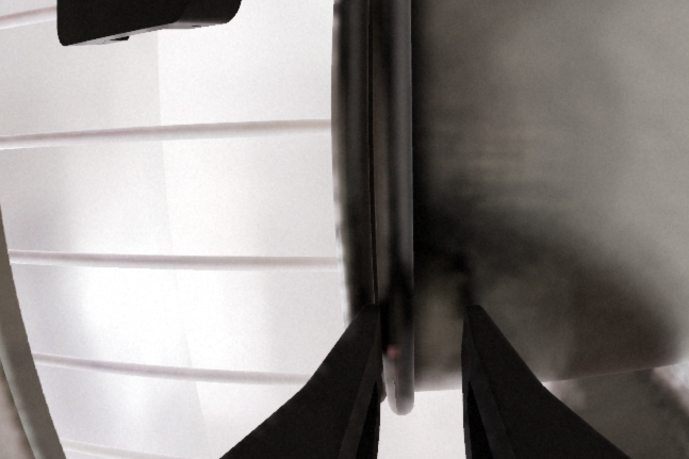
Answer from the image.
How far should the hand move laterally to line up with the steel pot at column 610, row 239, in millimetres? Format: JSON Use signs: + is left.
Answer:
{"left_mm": -37}
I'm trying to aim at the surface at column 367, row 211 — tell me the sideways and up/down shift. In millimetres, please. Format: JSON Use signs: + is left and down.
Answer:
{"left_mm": 10, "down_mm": -24}
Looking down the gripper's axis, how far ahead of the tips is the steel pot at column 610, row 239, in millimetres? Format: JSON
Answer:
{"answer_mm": 6}
